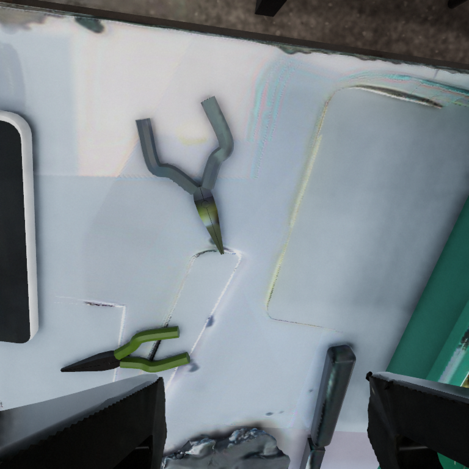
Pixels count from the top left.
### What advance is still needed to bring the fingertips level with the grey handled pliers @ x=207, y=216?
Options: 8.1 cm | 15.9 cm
15.9 cm

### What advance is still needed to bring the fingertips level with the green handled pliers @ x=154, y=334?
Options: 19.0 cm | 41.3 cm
19.0 cm

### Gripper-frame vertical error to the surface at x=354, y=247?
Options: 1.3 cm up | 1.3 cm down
1.3 cm up

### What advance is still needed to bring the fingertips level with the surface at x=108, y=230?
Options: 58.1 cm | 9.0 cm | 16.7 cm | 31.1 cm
16.7 cm

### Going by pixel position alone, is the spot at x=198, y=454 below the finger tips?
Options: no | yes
yes

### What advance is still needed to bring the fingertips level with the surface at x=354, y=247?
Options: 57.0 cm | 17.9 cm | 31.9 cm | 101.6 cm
17.9 cm

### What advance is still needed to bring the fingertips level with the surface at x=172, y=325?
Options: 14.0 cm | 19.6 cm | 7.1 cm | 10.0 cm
19.6 cm

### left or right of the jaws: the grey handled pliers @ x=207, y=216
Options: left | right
left

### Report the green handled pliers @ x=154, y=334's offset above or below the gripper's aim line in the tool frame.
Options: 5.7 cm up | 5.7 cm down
5.7 cm down

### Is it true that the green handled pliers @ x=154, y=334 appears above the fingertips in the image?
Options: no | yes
yes

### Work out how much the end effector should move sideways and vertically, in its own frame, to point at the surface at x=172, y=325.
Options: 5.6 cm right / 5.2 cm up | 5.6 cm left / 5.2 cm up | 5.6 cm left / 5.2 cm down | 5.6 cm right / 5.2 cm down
5.6 cm left / 5.2 cm down

